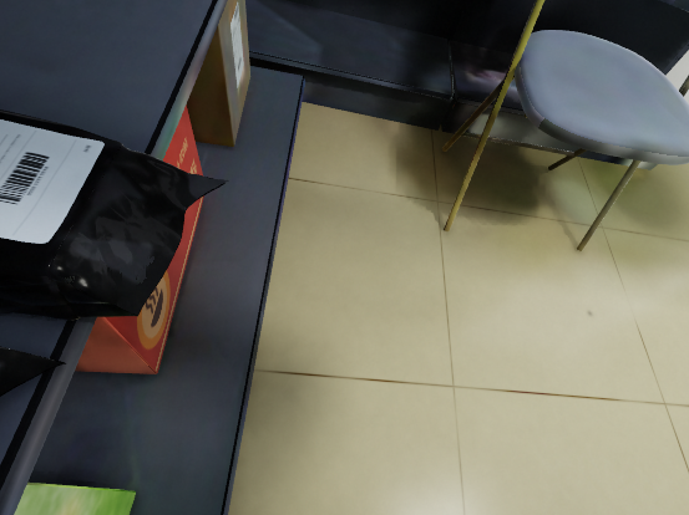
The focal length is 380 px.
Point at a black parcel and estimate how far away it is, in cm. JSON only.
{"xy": [64, 258], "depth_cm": 22.4}
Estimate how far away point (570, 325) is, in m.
1.115
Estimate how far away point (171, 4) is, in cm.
45.3
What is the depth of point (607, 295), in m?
1.199
